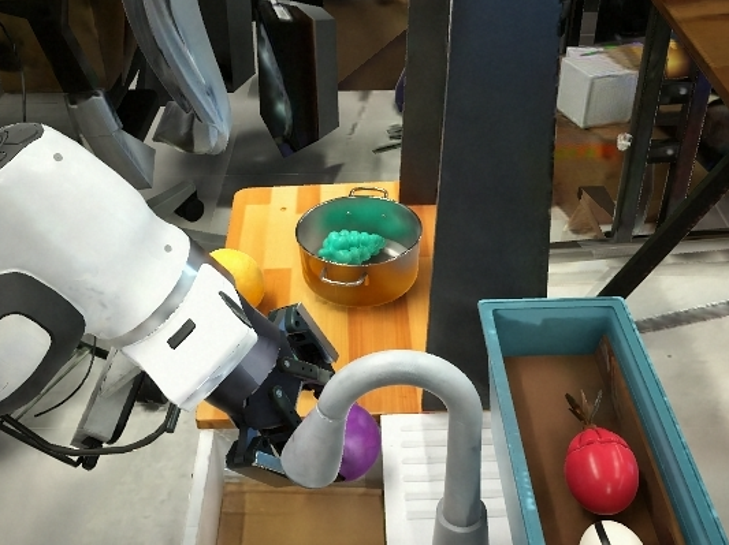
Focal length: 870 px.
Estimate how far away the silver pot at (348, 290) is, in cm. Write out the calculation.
Physical size ≈ 12.0 cm
Edge pixels: (299, 247), (419, 247)
Apparent size = 419 - 299 = 120 px
Depth = focal length * physical size / apparent size = 870 * 12.0 / 120 = 87.0 cm
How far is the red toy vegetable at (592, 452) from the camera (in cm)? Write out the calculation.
Physical size ≈ 3.7 cm
Edge pixels: (567, 452), (633, 452)
Apparent size = 633 - 567 = 66 px
Depth = focal length * physical size / apparent size = 870 * 3.7 / 66 = 48.8 cm
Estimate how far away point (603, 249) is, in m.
1.774
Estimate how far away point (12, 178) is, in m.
0.474
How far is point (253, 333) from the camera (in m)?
0.520
